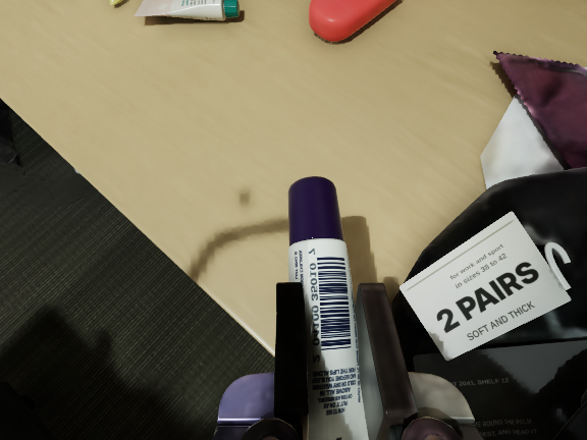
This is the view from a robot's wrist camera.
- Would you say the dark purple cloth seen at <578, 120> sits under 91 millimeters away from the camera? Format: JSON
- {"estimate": false}
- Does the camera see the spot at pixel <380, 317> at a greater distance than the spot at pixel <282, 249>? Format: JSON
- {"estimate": false}
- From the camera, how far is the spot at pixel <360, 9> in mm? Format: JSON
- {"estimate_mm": 234}
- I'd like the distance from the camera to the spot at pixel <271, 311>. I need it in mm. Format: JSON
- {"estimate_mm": 187}
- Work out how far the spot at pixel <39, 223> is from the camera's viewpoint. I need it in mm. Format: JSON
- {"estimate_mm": 1024}
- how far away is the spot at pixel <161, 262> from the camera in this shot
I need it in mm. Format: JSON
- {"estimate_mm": 981}
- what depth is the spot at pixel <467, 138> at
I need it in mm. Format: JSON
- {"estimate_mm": 221}
